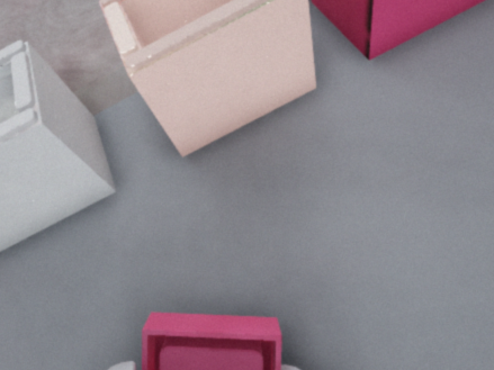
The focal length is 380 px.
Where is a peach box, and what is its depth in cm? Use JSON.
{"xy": [243, 60], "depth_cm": 13.0}
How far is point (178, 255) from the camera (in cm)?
13.6
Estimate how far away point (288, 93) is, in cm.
15.1
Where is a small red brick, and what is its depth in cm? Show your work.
Position in the image: (214, 343)
Edge pixels: (141, 353), (281, 359)
Apparent size = sqrt((281 - 141)^2 + (359 - 353)^2) = 140 px
True size: about 3.2 cm
Distance from the camera = focal length * true size / apparent size = 380 * 3.2 / 140 = 8.7 cm
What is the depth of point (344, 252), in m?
0.120
